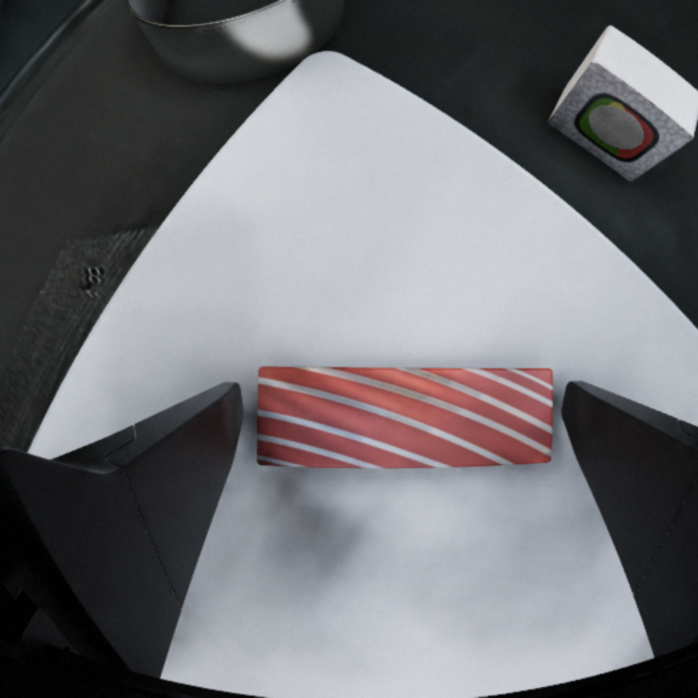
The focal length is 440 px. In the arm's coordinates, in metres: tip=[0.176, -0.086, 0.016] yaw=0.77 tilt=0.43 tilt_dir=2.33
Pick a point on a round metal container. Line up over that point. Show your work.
Round metal container: pixel (256, 32)
Where the gripper would land: (406, 402)
Offset right in the image ≈ -0.043 m
Offset up in the image ≈ 0.107 m
Image right, in the arm's axes = (cos(yaw), sin(yaw)) = (cos(0.77), sin(0.77)) = (0.718, 0.696)
Image up, in the arm's axes = (-sin(yaw), cos(yaw)) = (-0.696, 0.718)
Move = offset right * image right + offset up * image up = -0.043 * (0.718, 0.696) + 0.107 * (-0.696, 0.718) = (-0.105, 0.047) m
New position = tip + move = (0.176, -0.086) + (-0.105, 0.047) = (0.071, -0.039) m
Length of the move = sqrt((-0.105)^2 + 0.047^2) = 0.115 m
Lined up already (within 0.02 m)? 0.115 >= 0.02, so no
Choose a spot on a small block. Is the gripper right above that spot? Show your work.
Small block: pixel (618, 102)
Where the gripper would land: (406, 402)
Offset right in the image ≈ 0.062 m
Offset up in the image ≈ 0.084 m
Image right, in the arm's axes = (cos(yaw), sin(yaw)) = (cos(0.77), sin(0.77)) = (0.718, 0.696)
Image up, in the arm's axes = (-sin(yaw), cos(yaw)) = (-0.696, 0.718)
Move = offset right * image right + offset up * image up = 0.062 * (0.718, 0.696) + 0.084 * (-0.696, 0.718) = (-0.014, 0.103) m
New position = tip + move = (0.176, -0.086) + (-0.014, 0.103) = (0.162, 0.017) m
Length of the move = sqrt((-0.014)^2 + 0.103^2) = 0.104 m
Lined up (within 0.02 m)? 0.104 >= 0.02, so no
